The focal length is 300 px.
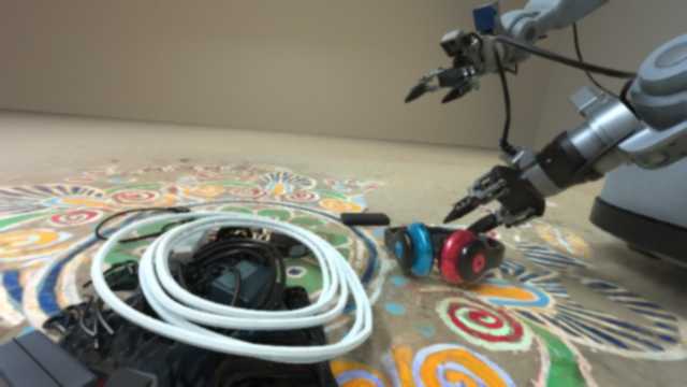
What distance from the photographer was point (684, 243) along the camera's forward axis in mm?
401

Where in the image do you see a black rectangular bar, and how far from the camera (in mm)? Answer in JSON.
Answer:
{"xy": [360, 218], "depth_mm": 598}

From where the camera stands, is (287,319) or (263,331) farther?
(263,331)

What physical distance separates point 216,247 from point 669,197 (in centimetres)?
60.2

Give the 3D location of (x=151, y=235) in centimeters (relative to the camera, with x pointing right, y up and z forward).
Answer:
(-29.5, -6.5, 46.2)

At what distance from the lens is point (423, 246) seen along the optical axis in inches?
15.48

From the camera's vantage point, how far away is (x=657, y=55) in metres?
0.293

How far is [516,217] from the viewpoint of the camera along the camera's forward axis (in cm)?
42.1

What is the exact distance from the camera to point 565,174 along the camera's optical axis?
0.353 metres

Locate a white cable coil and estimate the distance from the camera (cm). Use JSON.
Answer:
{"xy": [169, 311], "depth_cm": 20.0}

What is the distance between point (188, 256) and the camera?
277 mm

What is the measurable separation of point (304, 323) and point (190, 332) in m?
0.074

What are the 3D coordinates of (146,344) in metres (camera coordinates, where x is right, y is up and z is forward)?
(-0.150, -0.114, 0.227)

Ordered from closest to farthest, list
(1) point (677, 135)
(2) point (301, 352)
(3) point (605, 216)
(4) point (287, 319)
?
1. (2) point (301, 352)
2. (4) point (287, 319)
3. (1) point (677, 135)
4. (3) point (605, 216)

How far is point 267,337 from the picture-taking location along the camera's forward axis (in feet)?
0.687

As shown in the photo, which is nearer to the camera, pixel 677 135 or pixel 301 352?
pixel 301 352

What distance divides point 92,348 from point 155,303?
75 mm

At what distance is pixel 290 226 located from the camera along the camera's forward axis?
1.306 ft

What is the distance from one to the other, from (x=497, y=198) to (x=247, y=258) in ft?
1.135
